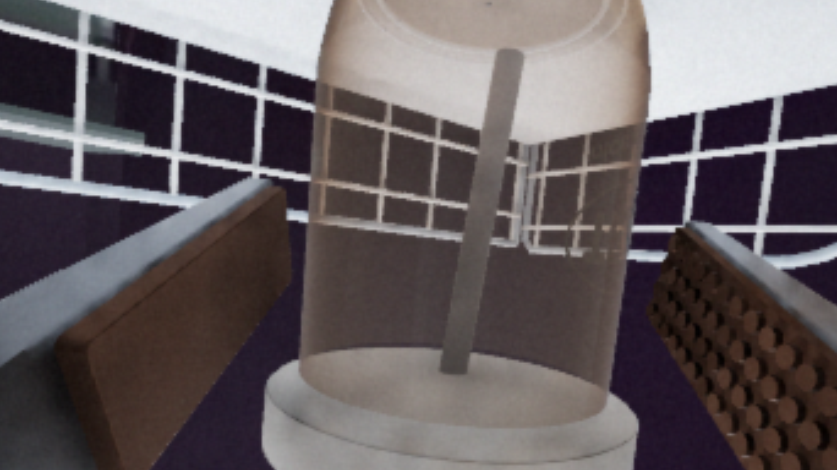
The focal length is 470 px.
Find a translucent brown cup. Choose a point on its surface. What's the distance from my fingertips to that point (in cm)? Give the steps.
Where the fingertips would meet: at (472, 231), depth ≈ 10.5 cm
Translucent brown cup: at (485, 395), depth ≈ 7.6 cm
Forward = object depth - fingertip depth = 7.6 - 10.5 = -2.9 cm
Right of the fingertips ≈ 0.0 cm
Down from the fingertips ≈ 3.0 cm
Distance = √(forward² + right² + down²) = √((-2.9)² + 0.0² + 3.0²) = 4.2 cm
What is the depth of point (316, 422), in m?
0.079
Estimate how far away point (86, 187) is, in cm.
13.8
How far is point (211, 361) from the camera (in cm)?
6.7
